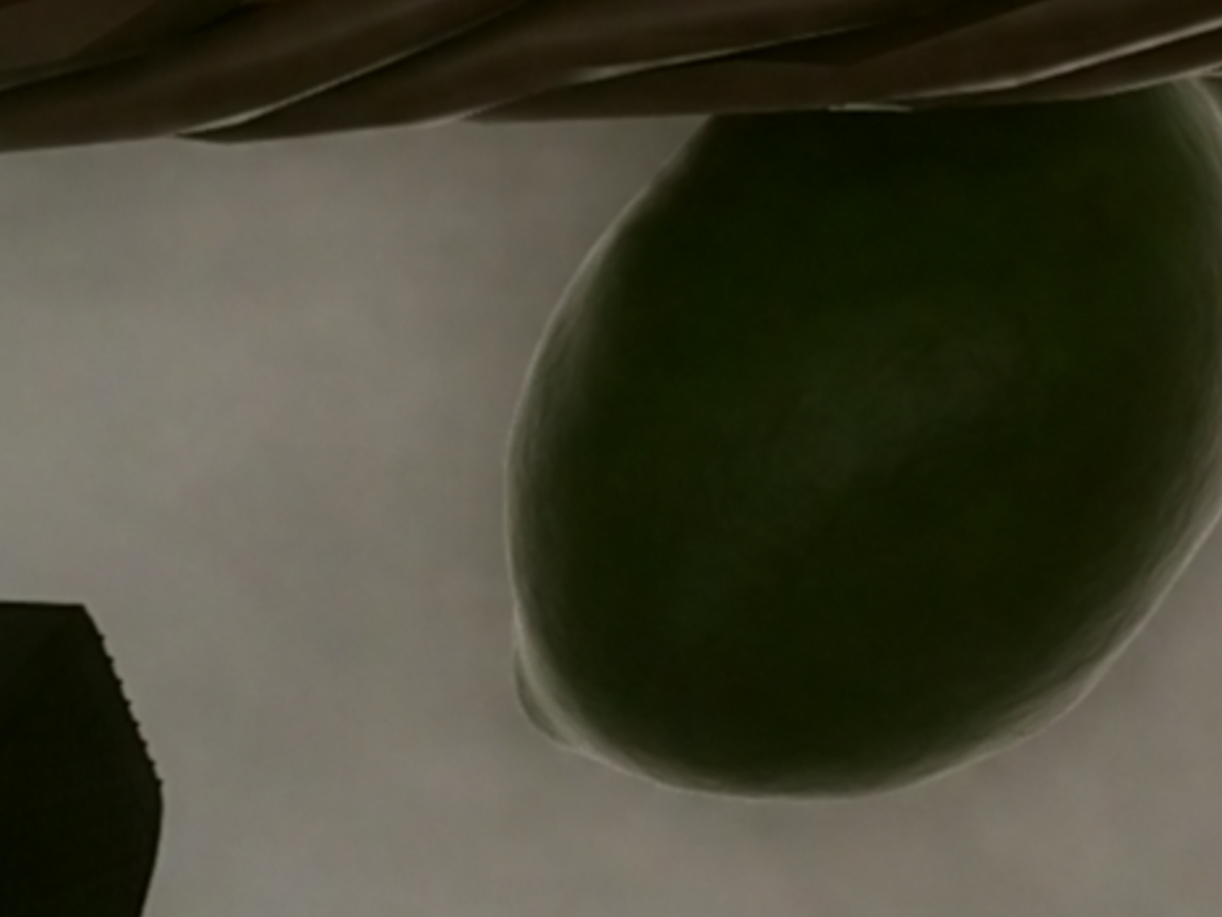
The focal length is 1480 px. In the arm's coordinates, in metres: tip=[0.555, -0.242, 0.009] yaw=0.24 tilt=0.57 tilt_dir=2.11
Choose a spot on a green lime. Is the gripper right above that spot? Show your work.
Green lime: at (977, 416)
Where the gripper would land: (820, 676)
Gap right in the picture ≈ 0.011 m
Gap up in the picture ≈ 0.019 m
Picture right, in the arm's axes = (cos(yaw), sin(yaw)) = (cos(0.24), sin(0.24)) = (0.971, 0.238)
Picture up, in the arm's axes = (-sin(yaw), cos(yaw)) = (-0.238, 0.971)
Move = gap right * picture right + gap up * picture up = 0.011 * (0.971, 0.238) + 0.019 * (-0.238, 0.971) = (0.006, 0.021) m
Target = tip + move = (0.555, -0.242) + (0.006, 0.021) = (0.561, -0.221) m
Length of the move = sqrt(0.006^2 + 0.021^2) = 0.022 m
Lined up (within 0.02 m)? 0.022 >= 0.02, so no
